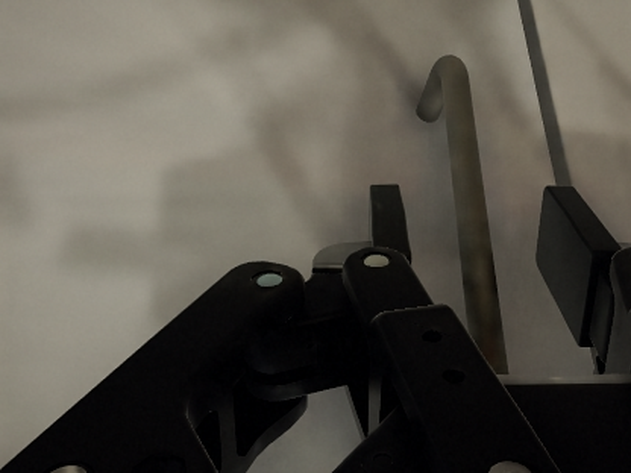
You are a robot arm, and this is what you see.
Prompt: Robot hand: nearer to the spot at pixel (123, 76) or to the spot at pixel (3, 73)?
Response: spot at pixel (123, 76)

